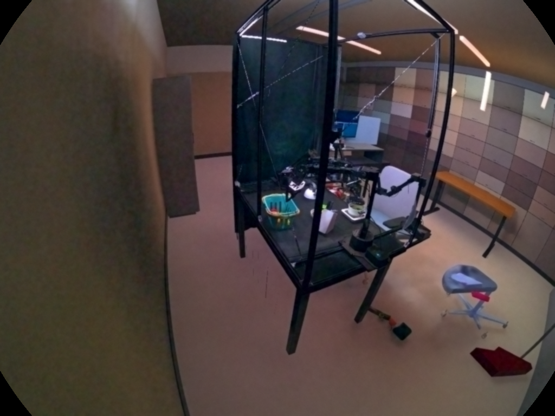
In this picture, how far from the camera is the blue basket @ <292, 205>? -> approximately 1371 millimetres
Can you tell me whether the point at <73, 343> or the point at <337, 91> is closer to the camera? -> the point at <73, 343>
For this image, is the point at <119, 62> less than 1900 millimetres away from the camera? Reply YES or NO. -> YES
How far does the camera sit from the point at <57, 101>? -> approximately 324 millimetres
What's the range from the camera to the point at <298, 303>? -> approximately 1012 millimetres
What depth would a depth sensor at the camera report for the point at <421, 232>? -> approximately 1245 millimetres
